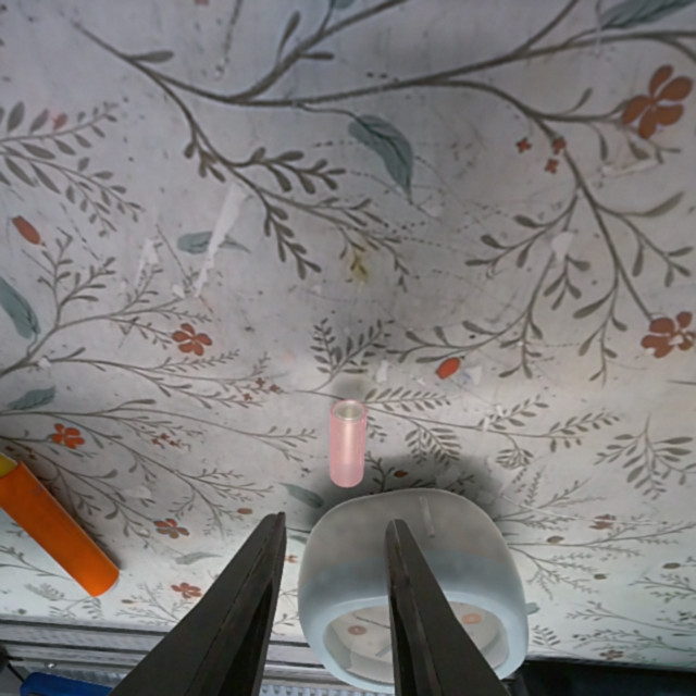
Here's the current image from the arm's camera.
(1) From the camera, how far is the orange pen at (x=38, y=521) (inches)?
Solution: Roughly 5.7 in.
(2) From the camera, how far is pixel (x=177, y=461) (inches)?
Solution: Roughly 5.6 in.
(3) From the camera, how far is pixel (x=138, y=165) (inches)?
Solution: Roughly 3.6 in.
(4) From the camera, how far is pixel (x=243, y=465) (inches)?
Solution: Roughly 5.6 in.
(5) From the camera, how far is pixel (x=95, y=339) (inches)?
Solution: Roughly 4.6 in.
